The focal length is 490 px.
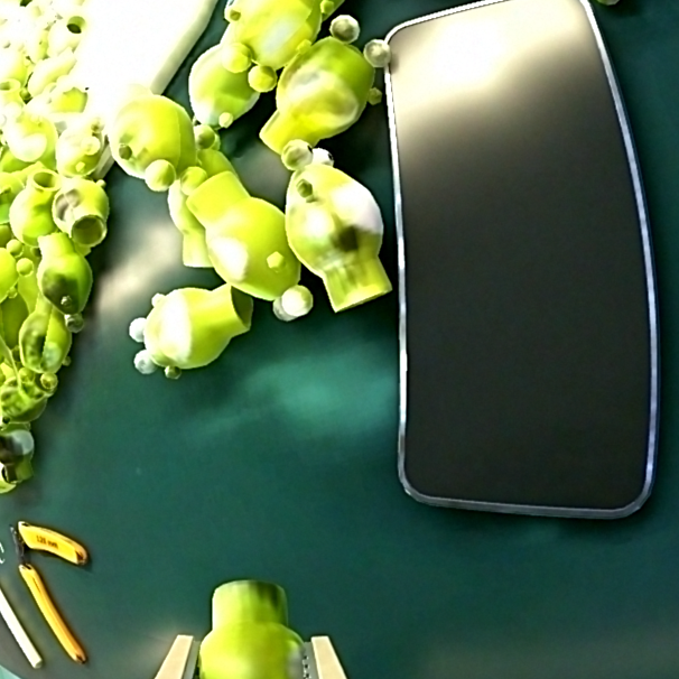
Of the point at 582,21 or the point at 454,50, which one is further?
the point at 454,50

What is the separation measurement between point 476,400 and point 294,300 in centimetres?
6.8

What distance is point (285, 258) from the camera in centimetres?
16.2

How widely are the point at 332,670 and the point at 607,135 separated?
6.27 inches

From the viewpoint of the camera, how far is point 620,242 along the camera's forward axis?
0.399ft

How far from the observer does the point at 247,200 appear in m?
0.16

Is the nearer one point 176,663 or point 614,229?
point 176,663

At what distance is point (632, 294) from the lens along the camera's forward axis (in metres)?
0.12

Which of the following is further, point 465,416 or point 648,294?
point 465,416

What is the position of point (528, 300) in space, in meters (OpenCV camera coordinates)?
(0.055, -0.011, 0.135)

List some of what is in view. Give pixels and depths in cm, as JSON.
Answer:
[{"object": "mobile phone", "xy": [567, 400], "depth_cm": 12.8}]

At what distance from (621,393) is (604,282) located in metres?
0.03

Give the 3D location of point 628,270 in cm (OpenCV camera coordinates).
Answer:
(8.2, -1.9, 12.0)

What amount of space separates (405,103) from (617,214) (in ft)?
0.26

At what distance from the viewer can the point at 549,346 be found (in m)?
0.13

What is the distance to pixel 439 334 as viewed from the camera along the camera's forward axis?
0.486ft

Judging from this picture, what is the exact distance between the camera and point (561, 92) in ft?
0.42

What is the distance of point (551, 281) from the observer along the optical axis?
0.431 feet
